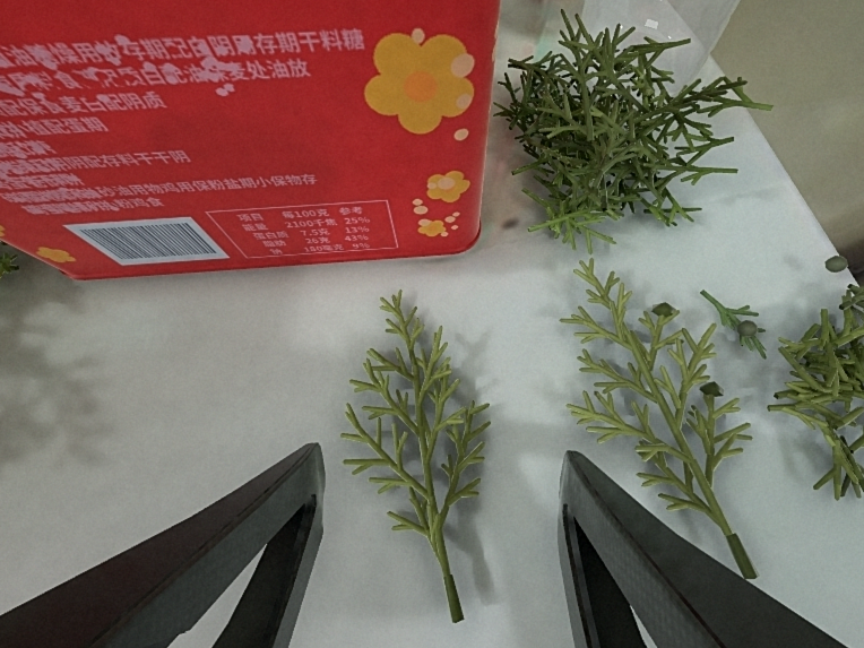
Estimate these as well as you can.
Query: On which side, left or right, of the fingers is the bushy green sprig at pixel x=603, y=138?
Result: right
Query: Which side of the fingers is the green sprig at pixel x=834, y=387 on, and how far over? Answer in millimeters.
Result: right by 128 mm
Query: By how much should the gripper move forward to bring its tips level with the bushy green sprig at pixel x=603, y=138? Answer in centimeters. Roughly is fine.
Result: 9 cm
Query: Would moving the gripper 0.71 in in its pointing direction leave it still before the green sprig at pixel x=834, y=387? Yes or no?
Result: yes
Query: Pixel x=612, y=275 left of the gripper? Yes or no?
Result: no
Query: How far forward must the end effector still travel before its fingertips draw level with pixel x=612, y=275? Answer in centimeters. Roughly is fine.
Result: 7 cm
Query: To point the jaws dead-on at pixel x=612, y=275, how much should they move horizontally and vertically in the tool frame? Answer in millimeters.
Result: right by 62 mm, then up by 31 mm
